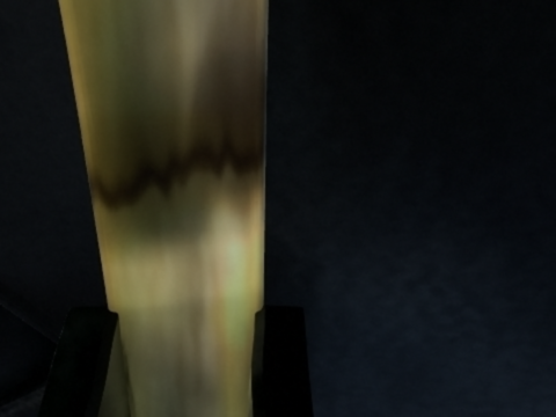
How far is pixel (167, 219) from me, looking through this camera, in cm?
9.0 cm.
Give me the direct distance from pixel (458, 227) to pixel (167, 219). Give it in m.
0.145 m.
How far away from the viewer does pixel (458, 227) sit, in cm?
21.9 cm.
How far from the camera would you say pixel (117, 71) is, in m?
0.080 m.
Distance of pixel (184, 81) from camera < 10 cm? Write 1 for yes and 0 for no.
1
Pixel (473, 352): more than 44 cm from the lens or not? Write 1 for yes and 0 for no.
0
